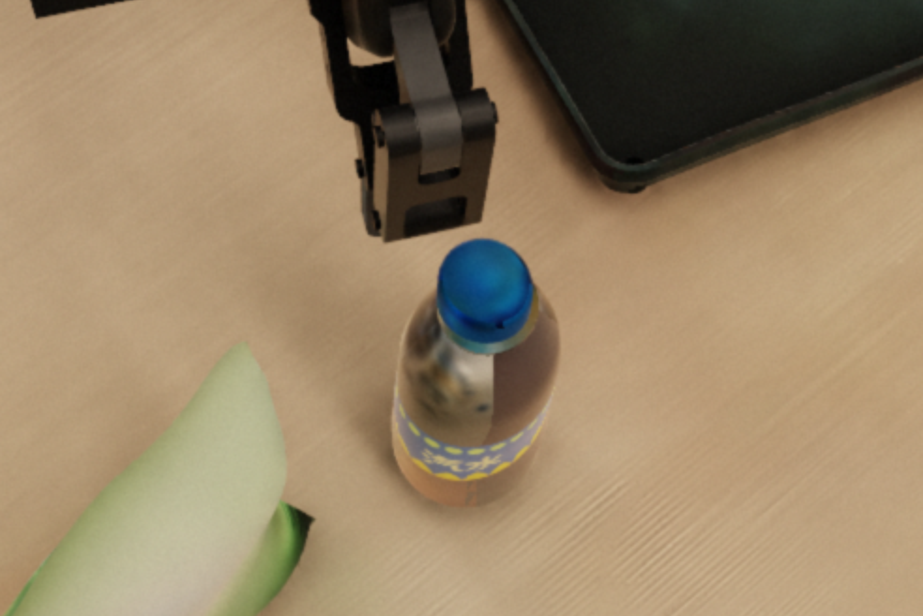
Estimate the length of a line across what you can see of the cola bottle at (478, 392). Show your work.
Actual size ≈ 5.5 cm
Endpoints: (396, 382), (551, 401)
Apparent size = √((551 - 396)² + (401 - 382)²) = 156 px
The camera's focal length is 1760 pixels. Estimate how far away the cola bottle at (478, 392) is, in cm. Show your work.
Depth = focal length · actual size / apparent size = 1760 · 5.5 / 156 = 62.1 cm
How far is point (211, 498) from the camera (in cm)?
53.8
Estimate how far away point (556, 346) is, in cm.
59.4
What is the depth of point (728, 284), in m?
0.729
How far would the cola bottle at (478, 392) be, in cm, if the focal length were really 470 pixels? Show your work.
Depth = focal length · actual size / apparent size = 470 · 5.5 / 156 = 16.6 cm
